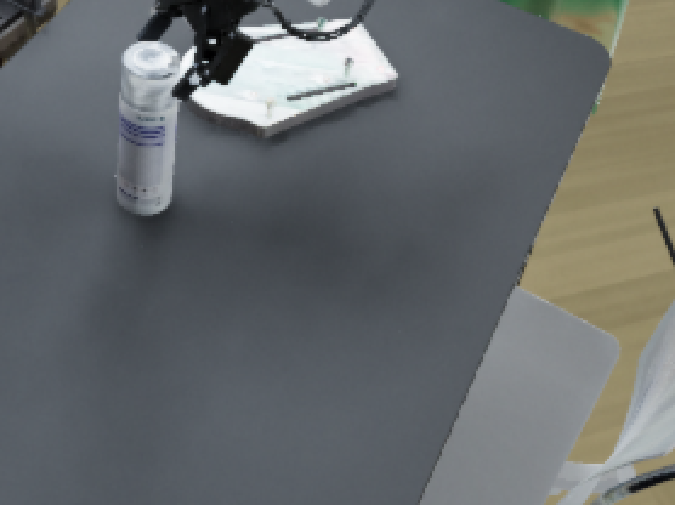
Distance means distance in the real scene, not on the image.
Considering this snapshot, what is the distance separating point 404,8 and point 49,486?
88.0 centimetres

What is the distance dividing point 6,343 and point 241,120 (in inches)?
16.21

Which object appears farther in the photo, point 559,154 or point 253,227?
point 559,154

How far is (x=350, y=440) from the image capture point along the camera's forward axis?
4.381ft

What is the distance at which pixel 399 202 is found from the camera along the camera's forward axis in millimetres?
1568

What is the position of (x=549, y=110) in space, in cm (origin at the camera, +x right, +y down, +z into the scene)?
(28.8, -19.3, 172.4)

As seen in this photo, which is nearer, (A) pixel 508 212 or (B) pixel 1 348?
(B) pixel 1 348

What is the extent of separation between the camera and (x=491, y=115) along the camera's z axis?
1700 millimetres

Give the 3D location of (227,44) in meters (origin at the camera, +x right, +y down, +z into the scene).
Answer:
(-0.111, -0.210, 1.313)

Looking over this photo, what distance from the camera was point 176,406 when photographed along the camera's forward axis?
133.4 centimetres

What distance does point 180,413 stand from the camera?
4.361 ft

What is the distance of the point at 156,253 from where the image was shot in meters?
1.462

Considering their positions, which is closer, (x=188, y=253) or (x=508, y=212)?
(x=188, y=253)

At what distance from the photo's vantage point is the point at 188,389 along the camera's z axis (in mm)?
1350

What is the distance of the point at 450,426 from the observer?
136.4 cm

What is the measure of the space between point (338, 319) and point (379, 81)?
0.386 metres

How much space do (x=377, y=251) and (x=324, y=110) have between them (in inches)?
9.15
